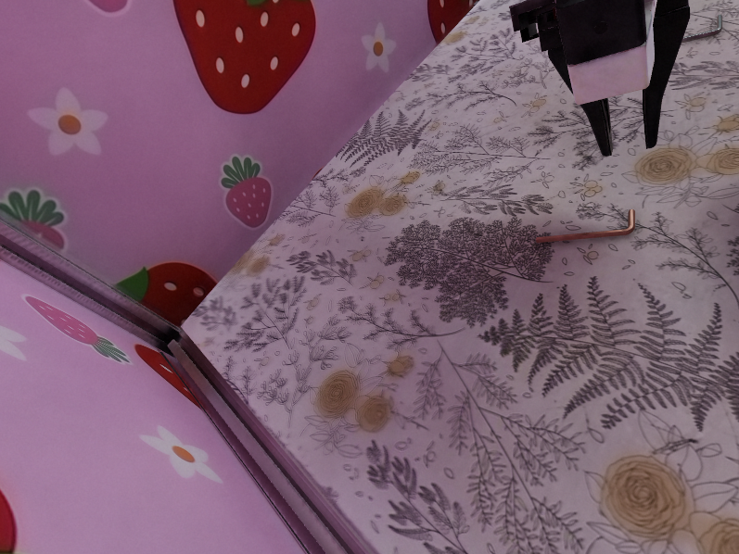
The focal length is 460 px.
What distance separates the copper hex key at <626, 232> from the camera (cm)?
30.9
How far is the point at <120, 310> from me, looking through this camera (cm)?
54.2
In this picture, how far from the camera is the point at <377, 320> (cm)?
38.3
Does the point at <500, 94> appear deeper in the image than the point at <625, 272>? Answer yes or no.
yes
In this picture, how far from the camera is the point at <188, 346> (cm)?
54.8
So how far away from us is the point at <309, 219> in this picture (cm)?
53.3
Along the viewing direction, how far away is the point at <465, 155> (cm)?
45.8
